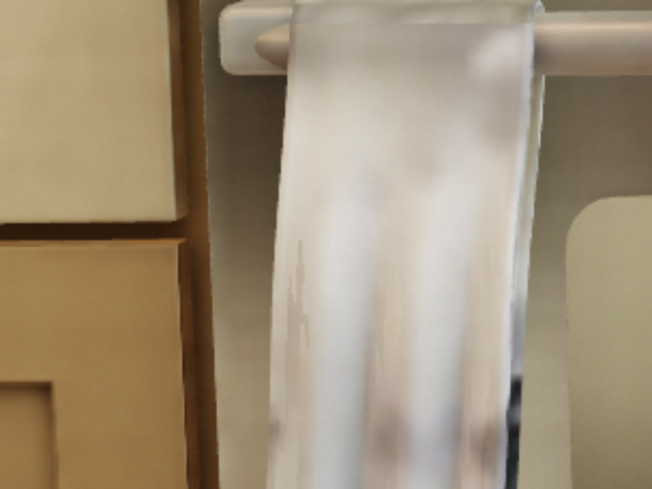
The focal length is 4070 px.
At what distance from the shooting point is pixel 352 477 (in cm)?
149.0

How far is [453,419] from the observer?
4.815ft

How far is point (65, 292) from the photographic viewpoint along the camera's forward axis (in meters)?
1.641

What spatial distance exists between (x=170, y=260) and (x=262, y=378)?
95 millimetres

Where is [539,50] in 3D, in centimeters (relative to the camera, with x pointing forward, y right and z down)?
(144.7, 7.6, -6.9)

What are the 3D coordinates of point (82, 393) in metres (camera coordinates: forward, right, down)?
(1.644, -0.098, 0.060)

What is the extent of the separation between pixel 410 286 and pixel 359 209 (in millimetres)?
36

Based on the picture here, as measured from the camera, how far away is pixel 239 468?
156.1 cm

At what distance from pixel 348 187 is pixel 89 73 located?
0.625 ft

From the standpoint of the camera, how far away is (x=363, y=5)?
148.3 cm

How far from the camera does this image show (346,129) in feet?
4.848

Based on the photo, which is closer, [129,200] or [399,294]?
[399,294]

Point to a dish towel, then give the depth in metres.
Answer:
[423,262], 1.456 metres

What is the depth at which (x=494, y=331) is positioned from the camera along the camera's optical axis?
1446 millimetres

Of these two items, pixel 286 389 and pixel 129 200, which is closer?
pixel 286 389

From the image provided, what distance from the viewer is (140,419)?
164.0 cm

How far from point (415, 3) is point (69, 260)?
0.232 m
